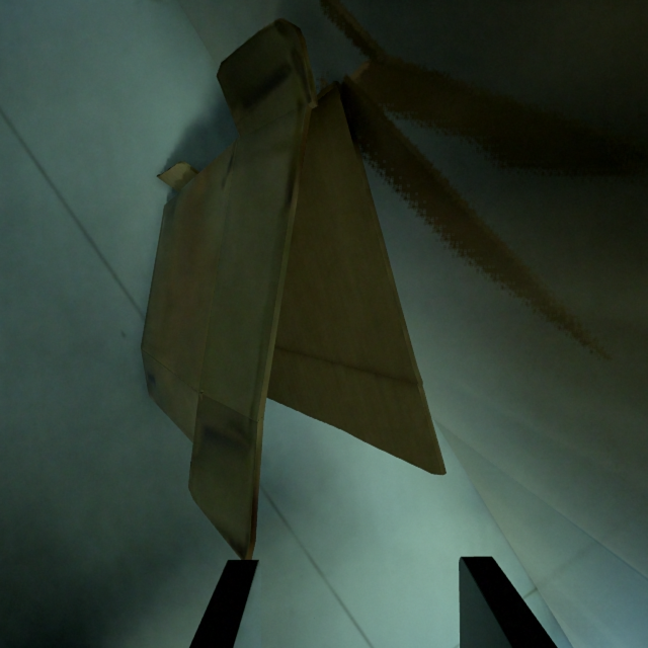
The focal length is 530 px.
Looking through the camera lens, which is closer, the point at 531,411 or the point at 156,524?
the point at 531,411

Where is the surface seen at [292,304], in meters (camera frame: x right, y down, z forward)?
(-0.020, -0.012, 0.330)

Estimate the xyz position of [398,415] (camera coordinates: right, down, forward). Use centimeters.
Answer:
(3.6, 4.5, 25.5)

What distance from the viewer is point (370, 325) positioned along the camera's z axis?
250mm

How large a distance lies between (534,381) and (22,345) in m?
0.426

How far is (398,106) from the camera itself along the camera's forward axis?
18.0 centimetres

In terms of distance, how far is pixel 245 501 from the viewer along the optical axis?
0.206m

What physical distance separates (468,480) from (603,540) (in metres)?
0.314

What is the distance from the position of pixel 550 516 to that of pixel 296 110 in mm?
270

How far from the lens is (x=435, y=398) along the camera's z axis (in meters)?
0.401

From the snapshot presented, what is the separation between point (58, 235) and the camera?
45.3 centimetres

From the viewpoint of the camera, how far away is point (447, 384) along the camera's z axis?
344mm

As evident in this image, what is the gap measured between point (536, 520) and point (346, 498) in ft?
0.722

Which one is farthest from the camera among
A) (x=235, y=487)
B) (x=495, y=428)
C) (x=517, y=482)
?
(x=517, y=482)

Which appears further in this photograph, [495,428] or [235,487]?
[495,428]

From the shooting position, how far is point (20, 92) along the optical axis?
0.435 metres

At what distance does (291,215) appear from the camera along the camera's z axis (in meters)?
0.202

